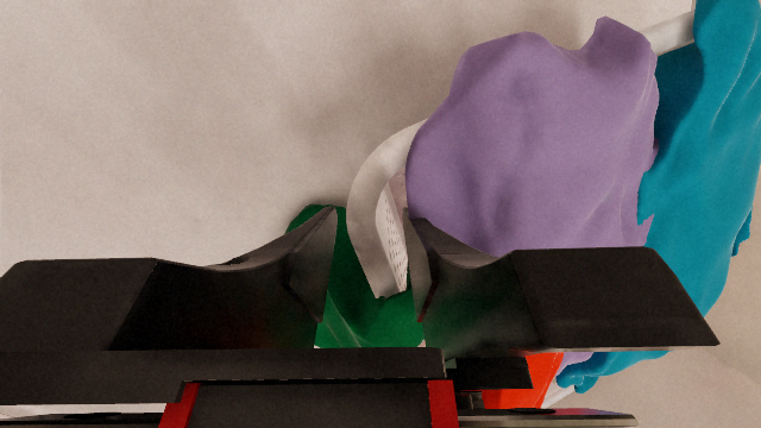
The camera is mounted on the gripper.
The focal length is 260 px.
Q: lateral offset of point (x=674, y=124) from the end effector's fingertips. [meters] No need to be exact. Just about 0.17 m right.
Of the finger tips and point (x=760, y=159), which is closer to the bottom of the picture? The finger tips are closer to the bottom edge than point (x=760, y=159).
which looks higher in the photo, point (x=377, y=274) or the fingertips The fingertips are higher in the photo.
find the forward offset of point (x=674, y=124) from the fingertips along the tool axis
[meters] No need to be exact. That'd be 0.04 m.
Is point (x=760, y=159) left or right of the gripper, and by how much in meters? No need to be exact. 0.26 m right or so.
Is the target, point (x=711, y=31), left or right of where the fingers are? From what I can see, right.
